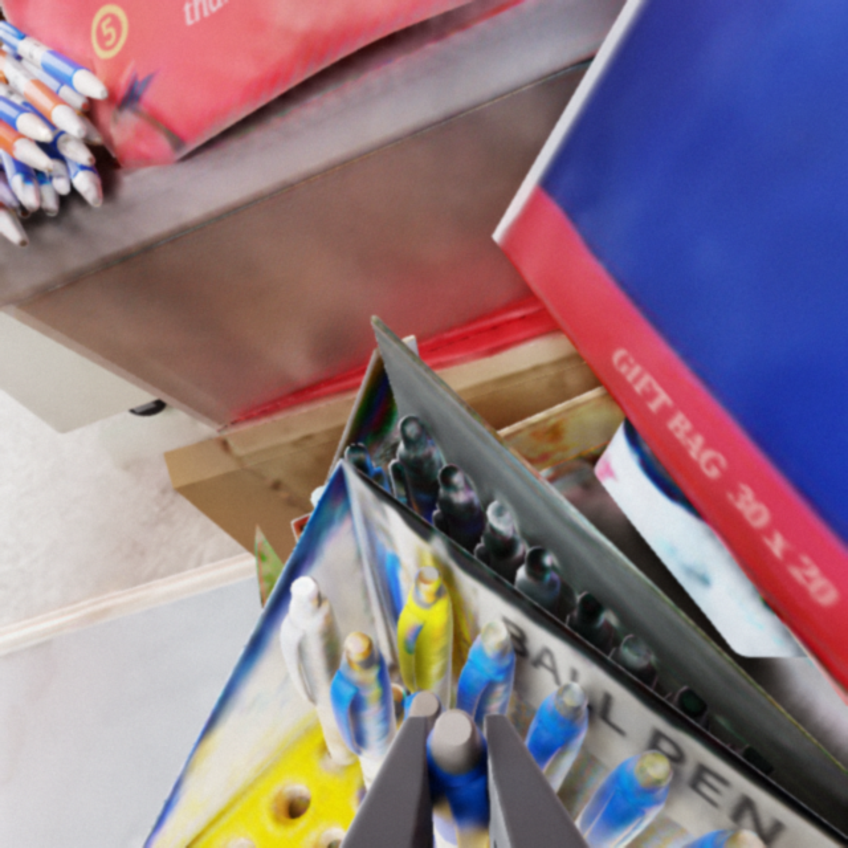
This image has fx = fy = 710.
How far into the scene is the blue white pen at (366, 688), counting from the camera, in cm? Number only. 12.9
How far does the orange white pen at (57, 105) sit from the gripper fingertips, in cm? Number only. 28.3
The blue white pen at (366, 688), relative to the gripper: left side or right side? left
